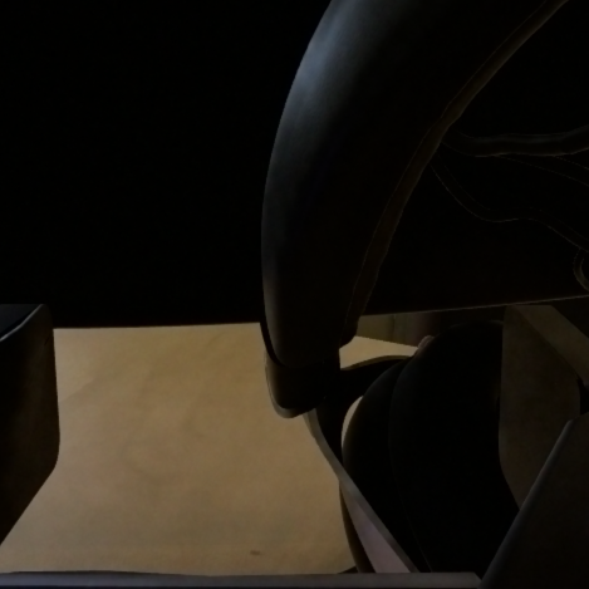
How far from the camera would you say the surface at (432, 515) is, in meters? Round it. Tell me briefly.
The surface at (432, 515) appears at a camera distance of 0.19m.
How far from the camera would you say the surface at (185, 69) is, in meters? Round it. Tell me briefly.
The surface at (185, 69) appears at a camera distance of 0.30m.
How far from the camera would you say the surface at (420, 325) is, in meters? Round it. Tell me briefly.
The surface at (420, 325) appears at a camera distance of 1.62m.
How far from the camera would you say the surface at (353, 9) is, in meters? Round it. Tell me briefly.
The surface at (353, 9) appears at a camera distance of 0.14m.
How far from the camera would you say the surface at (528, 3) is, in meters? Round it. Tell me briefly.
The surface at (528, 3) appears at a camera distance of 0.13m.
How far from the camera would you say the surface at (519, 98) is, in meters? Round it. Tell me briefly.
The surface at (519, 98) appears at a camera distance of 0.33m.
